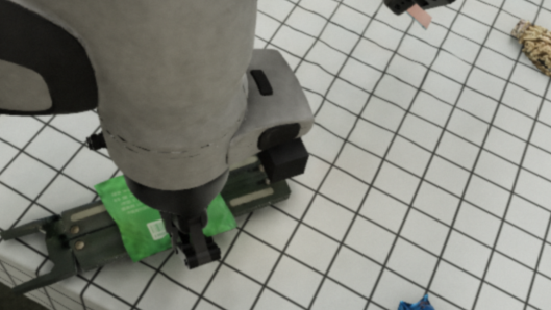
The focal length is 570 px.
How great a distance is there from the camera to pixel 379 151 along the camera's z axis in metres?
0.63

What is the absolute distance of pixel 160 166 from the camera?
33.0 cm

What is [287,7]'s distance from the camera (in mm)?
720

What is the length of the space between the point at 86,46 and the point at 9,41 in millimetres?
30

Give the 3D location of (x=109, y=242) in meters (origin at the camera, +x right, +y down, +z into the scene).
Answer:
(-0.151, 0.080, 0.531)

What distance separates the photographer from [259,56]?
15.12 inches

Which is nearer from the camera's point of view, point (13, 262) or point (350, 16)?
point (13, 262)

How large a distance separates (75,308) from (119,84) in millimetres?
360

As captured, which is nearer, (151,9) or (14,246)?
(151,9)

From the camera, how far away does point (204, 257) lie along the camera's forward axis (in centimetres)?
42.0

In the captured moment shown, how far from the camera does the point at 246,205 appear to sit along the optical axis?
563 mm

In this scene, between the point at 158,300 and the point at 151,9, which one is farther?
the point at 158,300

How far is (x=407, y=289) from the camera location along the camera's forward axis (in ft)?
1.81

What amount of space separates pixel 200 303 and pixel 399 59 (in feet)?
1.23

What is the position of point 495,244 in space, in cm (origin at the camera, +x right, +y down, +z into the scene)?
(22.7, 9.3, 58.4)

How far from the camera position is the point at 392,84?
67.6 centimetres
